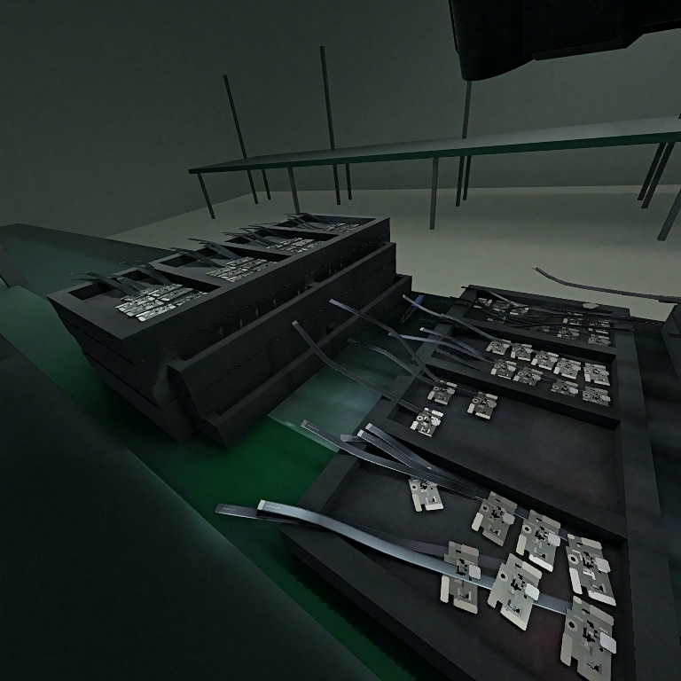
Quick one: the dark grey tray located at column 615, row 496 nearer the lens than the surface at column 592, row 554? True or false?
False
Please estimate how far the surface at column 419, row 655 lies from the circuit board located at column 467, row 603.
About 4.2 cm
Any idea how far the dark grey tray located at column 615, row 496 is from the surface at column 555, row 326?
About 25.9 cm
What depth would a depth sensor at the camera report for the circuit board located at column 467, row 603?
About 18.8 cm
Range to the surface at column 384, row 528?
About 23.0 cm
